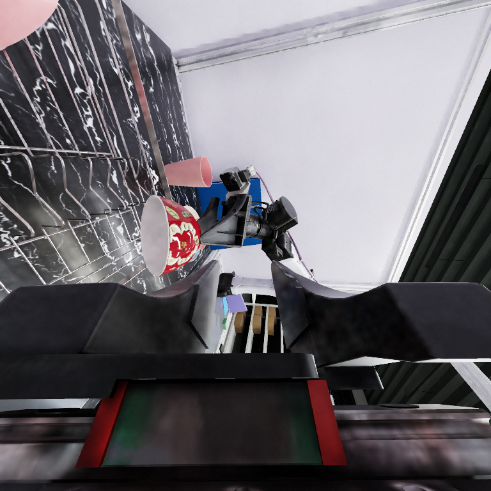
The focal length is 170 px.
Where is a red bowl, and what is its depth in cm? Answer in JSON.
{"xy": [162, 241], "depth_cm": 29.9}
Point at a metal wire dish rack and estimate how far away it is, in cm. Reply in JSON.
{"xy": [90, 222], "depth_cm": 28.0}
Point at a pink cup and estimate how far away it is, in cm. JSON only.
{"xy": [186, 174], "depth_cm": 47.6}
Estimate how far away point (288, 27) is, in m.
0.53
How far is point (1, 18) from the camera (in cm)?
15.3
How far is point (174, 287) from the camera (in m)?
0.08
